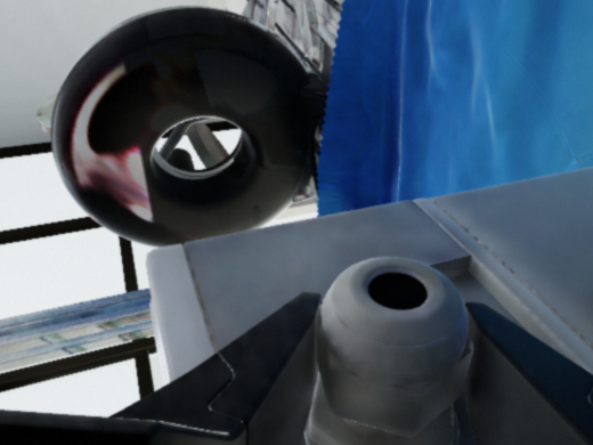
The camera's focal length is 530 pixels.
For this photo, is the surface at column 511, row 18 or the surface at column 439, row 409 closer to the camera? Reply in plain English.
The nearer one is the surface at column 439, row 409.

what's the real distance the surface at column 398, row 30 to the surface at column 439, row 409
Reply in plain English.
Looks like 13.4 inches.

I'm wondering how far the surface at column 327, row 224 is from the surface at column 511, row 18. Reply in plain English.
About 6.4 inches, straight-line.

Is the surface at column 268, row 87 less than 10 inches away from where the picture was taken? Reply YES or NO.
NO

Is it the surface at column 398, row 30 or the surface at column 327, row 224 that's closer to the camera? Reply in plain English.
That's the surface at column 327, row 224.

